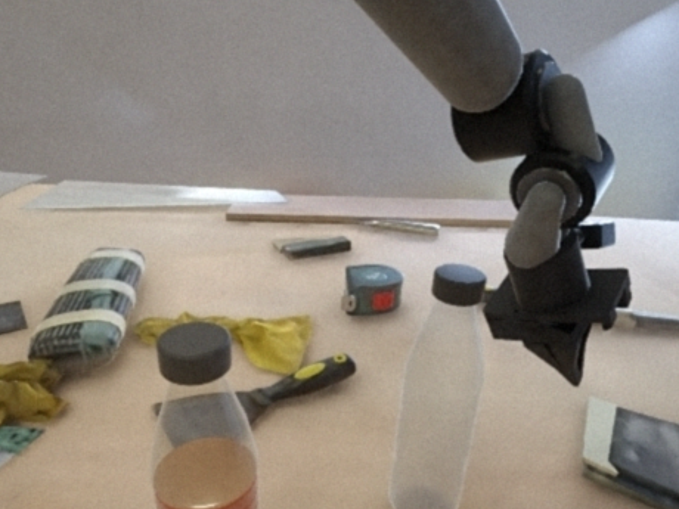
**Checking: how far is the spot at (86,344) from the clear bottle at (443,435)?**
0.375 meters

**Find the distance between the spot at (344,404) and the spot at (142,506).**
0.204 meters

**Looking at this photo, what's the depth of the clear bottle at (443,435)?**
0.333 meters

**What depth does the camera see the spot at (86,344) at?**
0.520 meters

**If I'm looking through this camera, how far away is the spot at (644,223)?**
1.151 meters

